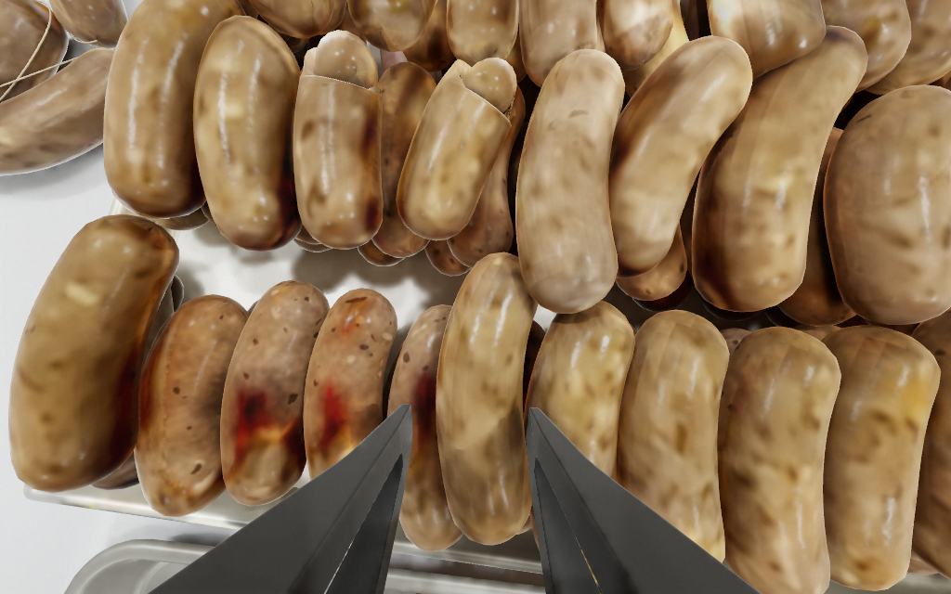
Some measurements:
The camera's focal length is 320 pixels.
### What's the sideways correction so the jaws line up with the sausage at (494,344)? Measure in cm.
0.8 centimetres right.

### Does pixel (696,120) appear on the right-hand side relative to the gripper? True or false?
True.

### What vertical jog, in the gripper frame, puts the fingertips in line with the sausage at (494,344)? Measure in cm.
2.2 centimetres up.

### Vertical offset of pixel (144,297) w.r.t. gripper axis, end-effector frame. Measure in cm.
3.2 centimetres up.

### What is the up/down distance the TCP must travel in the tool frame to align with pixel (696,120)? Measure in cm.
9.3 centimetres up.

### Would you say pixel (354,385) is left or right of the gripper?
Left.

